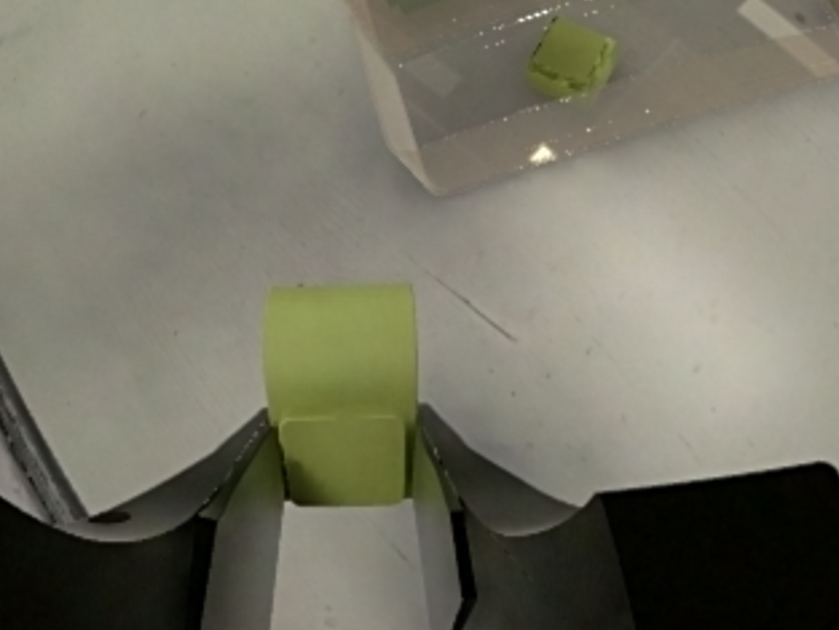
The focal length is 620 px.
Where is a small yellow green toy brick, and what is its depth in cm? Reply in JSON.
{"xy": [566, 71], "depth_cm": 24.2}
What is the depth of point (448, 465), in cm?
9.8
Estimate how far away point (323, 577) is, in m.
0.298
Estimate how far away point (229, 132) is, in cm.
33.4
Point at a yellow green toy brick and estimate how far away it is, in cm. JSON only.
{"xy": [317, 382], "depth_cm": 12.6}
